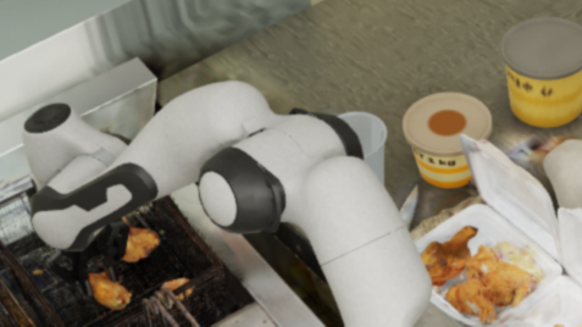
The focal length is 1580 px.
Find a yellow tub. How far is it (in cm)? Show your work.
Pixel: (544, 64)
Edges: (546, 17), (546, 128)
Size in the image = 128 − 17 = 111 px
Real size ≈ 18.7 cm
Distance = focal length × real size ÷ size in the image = 1580 × 18.7 ÷ 111 = 266.2 cm
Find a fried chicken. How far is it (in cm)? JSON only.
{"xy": [106, 292], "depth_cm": 238.7}
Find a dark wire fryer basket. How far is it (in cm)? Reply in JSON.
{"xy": [45, 314], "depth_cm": 235.2}
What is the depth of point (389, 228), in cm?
178.8
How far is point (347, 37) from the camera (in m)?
2.852
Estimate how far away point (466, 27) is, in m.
2.845
